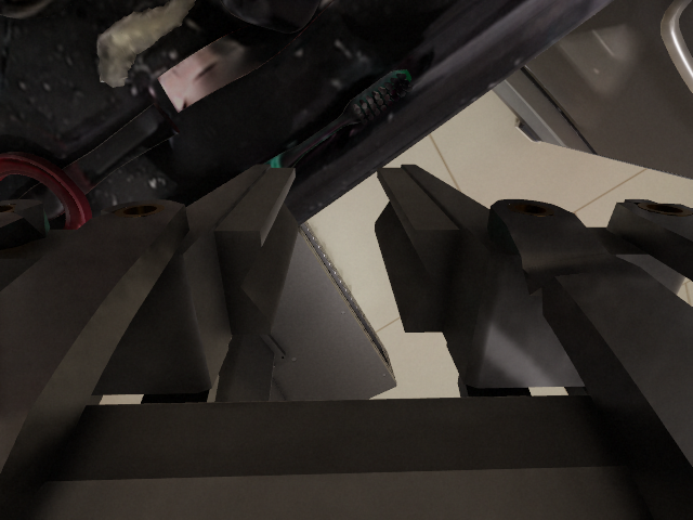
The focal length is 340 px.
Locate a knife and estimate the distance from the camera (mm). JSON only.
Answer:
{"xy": [224, 55], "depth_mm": 163}

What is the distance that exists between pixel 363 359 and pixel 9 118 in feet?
2.696

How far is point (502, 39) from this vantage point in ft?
0.509

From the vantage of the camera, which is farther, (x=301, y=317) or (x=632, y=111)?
(x=301, y=317)

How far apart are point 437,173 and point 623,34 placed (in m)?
0.668

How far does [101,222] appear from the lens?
42 millimetres

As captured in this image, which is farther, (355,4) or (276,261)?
(355,4)

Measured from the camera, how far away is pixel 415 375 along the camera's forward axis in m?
1.526

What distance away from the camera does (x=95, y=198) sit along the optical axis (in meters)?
0.190

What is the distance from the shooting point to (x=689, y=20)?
36.5cm

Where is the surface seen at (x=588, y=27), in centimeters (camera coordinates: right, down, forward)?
(33.9, -32.5, 47.9)

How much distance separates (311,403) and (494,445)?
1.2 cm

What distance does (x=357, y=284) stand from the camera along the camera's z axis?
1274 mm

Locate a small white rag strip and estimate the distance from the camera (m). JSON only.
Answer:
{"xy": [123, 43], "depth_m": 0.153}

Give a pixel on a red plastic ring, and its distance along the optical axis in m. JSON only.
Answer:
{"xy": [72, 207], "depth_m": 0.181}

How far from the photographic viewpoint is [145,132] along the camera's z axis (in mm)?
170

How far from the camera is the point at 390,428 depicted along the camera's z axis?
0.071 ft

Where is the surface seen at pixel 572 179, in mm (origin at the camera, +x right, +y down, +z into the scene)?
(771, -276, 1169)

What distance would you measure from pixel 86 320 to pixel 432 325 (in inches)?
2.15

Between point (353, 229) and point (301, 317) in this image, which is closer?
point (301, 317)
